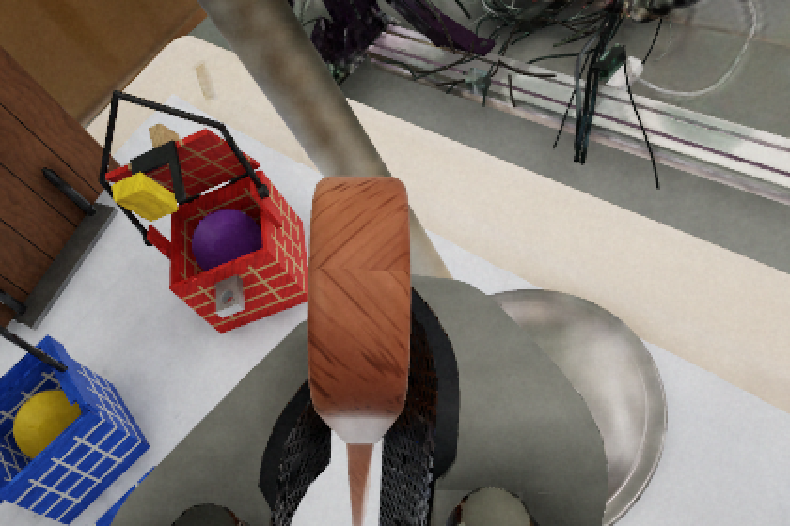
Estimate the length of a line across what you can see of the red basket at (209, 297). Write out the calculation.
Real span ≈ 17.0 cm
Edges: (114, 90), (278, 311)
Span in pixels = √((278 - 114)² + (311 - 90)²) = 275 px
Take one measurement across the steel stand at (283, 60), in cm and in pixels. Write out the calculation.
Real span ≈ 1.8 cm
Edges: (255, 81), (311, 41)
Span in pixels = √((311 - 255)² + (81 - 41)²) = 69 px
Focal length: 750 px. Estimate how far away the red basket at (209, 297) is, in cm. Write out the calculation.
Distance = focal length · real span / span in pixels = 750 · 17.0 / 275 = 46.4 cm
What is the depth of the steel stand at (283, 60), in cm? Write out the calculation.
Distance = focal length · real span / span in pixels = 750 · 1.8 / 69 = 19.6 cm
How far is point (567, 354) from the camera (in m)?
0.388
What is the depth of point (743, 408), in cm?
35.1
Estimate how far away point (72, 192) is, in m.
0.621
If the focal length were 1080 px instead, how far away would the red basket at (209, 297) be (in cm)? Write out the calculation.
Distance = focal length · real span / span in pixels = 1080 · 17.0 / 275 = 66.8 cm
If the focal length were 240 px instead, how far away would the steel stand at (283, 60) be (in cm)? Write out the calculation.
Distance = focal length · real span / span in pixels = 240 · 1.8 / 69 = 6.3 cm
